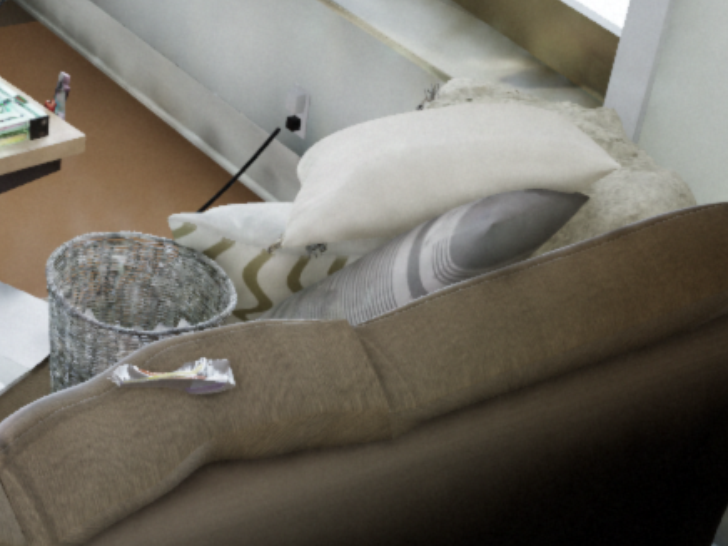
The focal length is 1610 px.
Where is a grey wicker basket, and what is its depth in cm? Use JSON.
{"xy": [65, 378], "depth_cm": 233.8}
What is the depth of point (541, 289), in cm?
213.2
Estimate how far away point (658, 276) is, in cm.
219.9
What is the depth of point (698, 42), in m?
2.832
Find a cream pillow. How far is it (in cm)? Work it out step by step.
Pixel: (348, 181)
Endpoints: (294, 200), (581, 129)
Apparent size = √((581 − 294)² + (200 − 129)²) = 296 px
Real size ≈ 42.4 cm
Depth = focal length × real size / apparent size = 1610 × 42.4 / 296 = 230.6 cm
